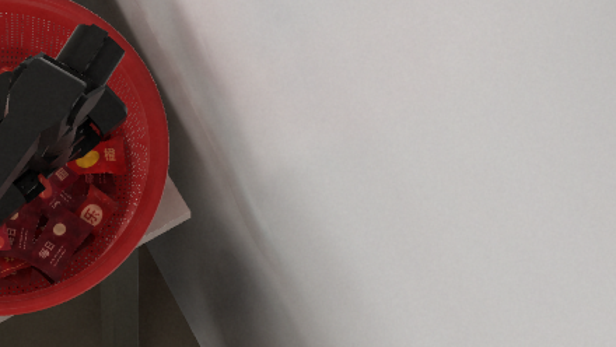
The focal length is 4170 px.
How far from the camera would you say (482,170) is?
11.033 ft

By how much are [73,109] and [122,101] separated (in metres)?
0.20

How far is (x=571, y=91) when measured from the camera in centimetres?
299.0

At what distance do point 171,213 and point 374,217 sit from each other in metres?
0.71

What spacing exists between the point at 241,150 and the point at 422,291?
1.736ft

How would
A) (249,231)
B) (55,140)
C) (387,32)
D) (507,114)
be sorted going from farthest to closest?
1. (249,231)
2. (55,140)
3. (387,32)
4. (507,114)

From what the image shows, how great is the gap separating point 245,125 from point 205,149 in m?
0.31

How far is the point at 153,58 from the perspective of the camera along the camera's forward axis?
456.2 centimetres

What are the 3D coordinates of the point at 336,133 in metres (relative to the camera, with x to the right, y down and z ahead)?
(0.026, -0.036, 3.811)

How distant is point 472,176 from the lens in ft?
11.18

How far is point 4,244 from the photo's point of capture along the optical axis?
175.54 inches

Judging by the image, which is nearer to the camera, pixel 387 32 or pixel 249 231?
pixel 387 32

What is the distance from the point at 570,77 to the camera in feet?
9.76

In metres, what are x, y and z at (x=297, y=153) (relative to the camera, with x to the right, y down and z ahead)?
(-0.010, -0.020, 4.026)

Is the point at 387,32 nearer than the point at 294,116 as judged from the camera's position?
Yes

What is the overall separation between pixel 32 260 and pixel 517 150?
1323 millimetres

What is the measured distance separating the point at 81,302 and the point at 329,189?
1348 millimetres

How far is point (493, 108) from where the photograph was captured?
3.23 m

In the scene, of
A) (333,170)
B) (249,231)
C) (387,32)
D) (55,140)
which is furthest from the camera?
(249,231)

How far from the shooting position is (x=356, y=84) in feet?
11.91

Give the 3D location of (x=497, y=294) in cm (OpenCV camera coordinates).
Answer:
(16.1, 10.3, 354.1)

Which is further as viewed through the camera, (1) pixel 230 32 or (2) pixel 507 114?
(1) pixel 230 32

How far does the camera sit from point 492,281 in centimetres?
353.6
